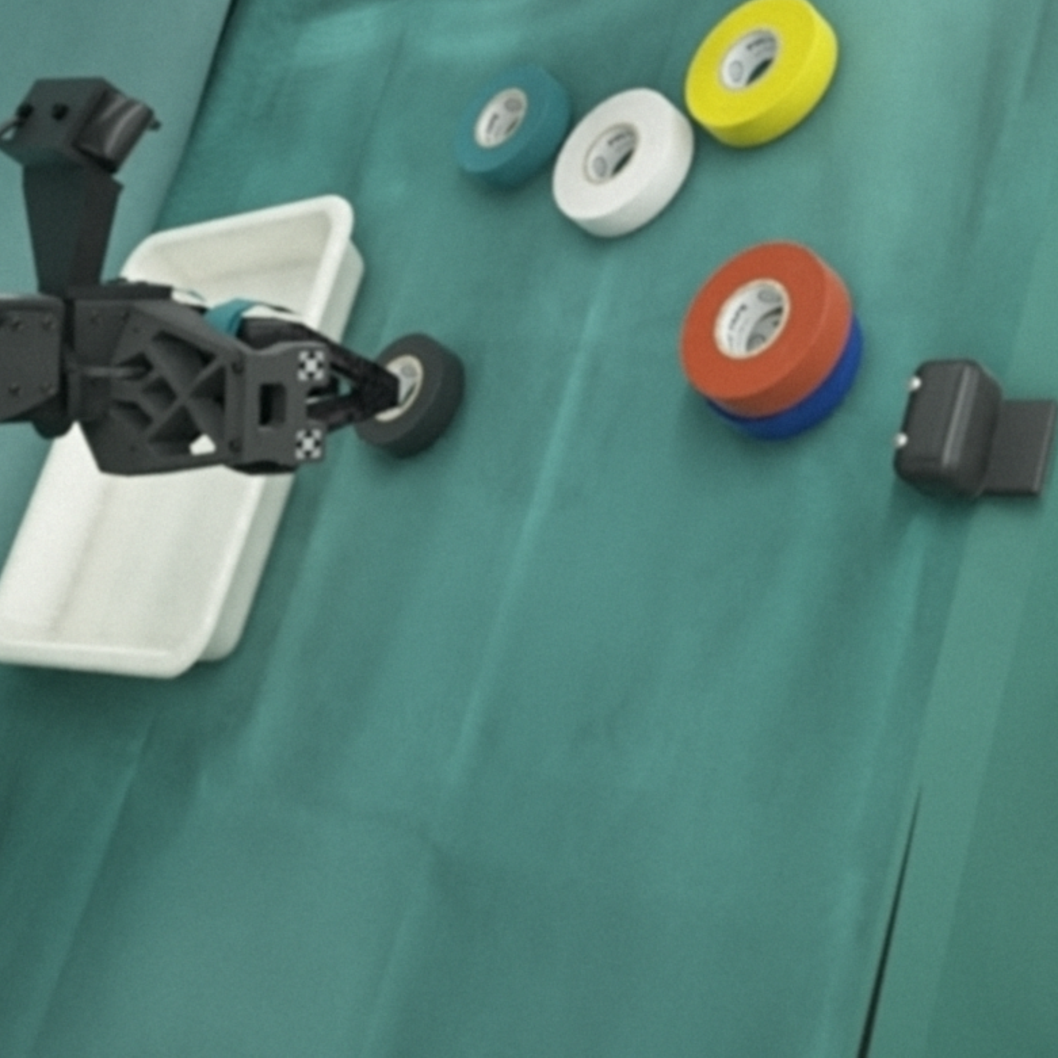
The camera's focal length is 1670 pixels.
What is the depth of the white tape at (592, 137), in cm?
84.1
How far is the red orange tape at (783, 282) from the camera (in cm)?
69.8
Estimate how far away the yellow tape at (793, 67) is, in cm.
79.3
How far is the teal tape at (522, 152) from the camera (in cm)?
92.2
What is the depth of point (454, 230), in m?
0.954
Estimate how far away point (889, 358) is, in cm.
70.7
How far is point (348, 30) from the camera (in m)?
1.138
